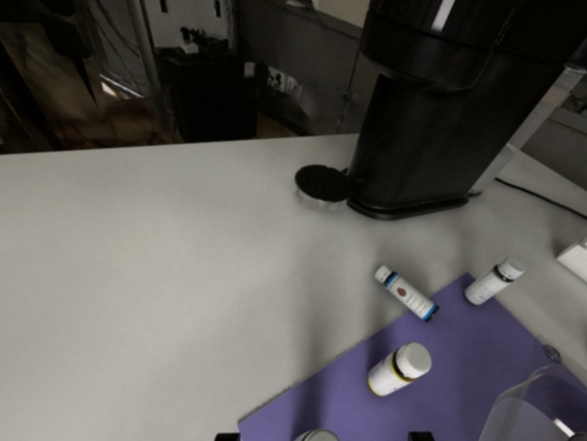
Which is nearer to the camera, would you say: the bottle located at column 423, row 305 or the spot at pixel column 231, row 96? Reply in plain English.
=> In the depth comparison of the bottle located at column 423, row 305 and the spot at pixel column 231, row 96, the closer one is the bottle located at column 423, row 305.
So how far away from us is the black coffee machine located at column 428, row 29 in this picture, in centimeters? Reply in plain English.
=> The estimated depth of the black coffee machine located at column 428, row 29 from the camera is 20.6 cm.
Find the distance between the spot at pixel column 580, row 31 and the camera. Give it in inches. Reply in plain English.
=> The distance between the lens and the spot at pixel column 580, row 31 is 9.7 in.
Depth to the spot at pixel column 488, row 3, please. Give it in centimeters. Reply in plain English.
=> From where the picture was taken, the spot at pixel column 488, row 3 is about 18.7 cm away.
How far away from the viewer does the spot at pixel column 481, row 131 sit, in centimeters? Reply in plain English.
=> The spot at pixel column 481, row 131 sits 31.4 cm from the camera.
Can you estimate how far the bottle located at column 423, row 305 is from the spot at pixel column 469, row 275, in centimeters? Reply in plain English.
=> In the real scene, the spot at pixel column 469, row 275 and the bottle located at column 423, row 305 are separated by 12.2 cm, point to point.
